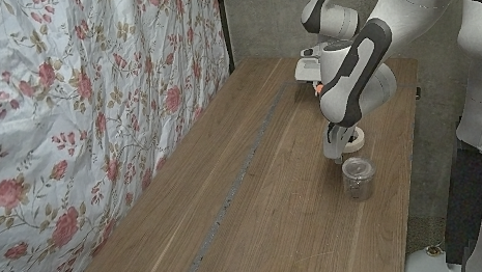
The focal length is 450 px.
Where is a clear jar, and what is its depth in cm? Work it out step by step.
Position in the image: (364, 181)
Opposite edges: (359, 155), (359, 202)
Apparent size = 202 - 155 = 47 px
Actual size ≈ 11.8 cm
Distance from the camera = focal length · actual size / apparent size = 450 · 11.8 / 47 = 113.0 cm
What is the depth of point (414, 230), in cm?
213.7
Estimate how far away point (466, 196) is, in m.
1.368
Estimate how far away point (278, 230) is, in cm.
111.7
